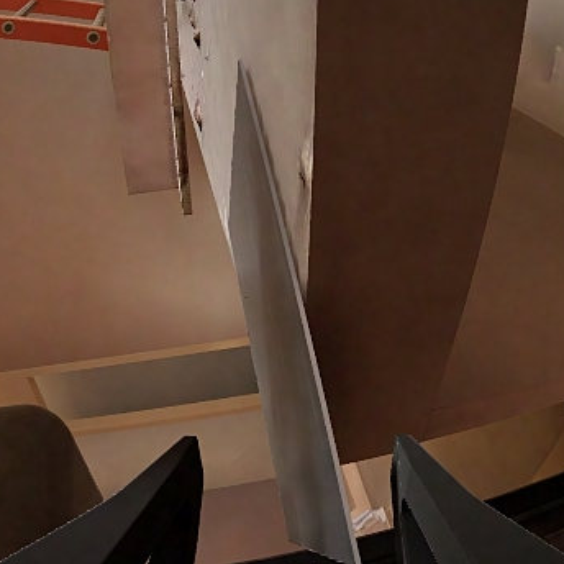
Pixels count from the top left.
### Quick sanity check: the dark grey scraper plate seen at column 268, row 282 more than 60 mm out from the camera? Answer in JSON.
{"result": true}

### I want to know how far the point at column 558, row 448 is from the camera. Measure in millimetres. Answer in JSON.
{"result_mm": 1045}

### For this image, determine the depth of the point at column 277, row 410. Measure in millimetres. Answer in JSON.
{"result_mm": 149}

